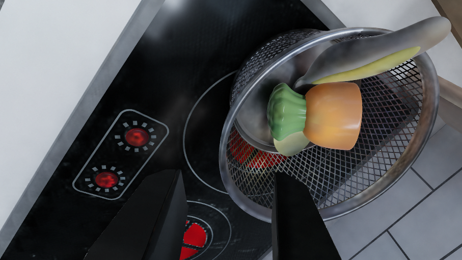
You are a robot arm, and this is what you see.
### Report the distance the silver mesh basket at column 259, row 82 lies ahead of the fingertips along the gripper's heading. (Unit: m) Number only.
0.017

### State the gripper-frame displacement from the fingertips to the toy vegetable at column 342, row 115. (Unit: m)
right: 0.052, up: 0.010, forward: 0.040

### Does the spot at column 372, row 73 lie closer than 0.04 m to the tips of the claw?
No.

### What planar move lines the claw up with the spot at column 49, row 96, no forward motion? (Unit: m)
left: 0.094, up: 0.015

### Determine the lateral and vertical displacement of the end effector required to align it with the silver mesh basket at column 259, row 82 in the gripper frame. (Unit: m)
right: 0.012, up: 0.038

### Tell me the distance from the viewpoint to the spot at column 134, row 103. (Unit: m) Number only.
0.148

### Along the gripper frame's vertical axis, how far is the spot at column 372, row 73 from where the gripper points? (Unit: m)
up: 0.040

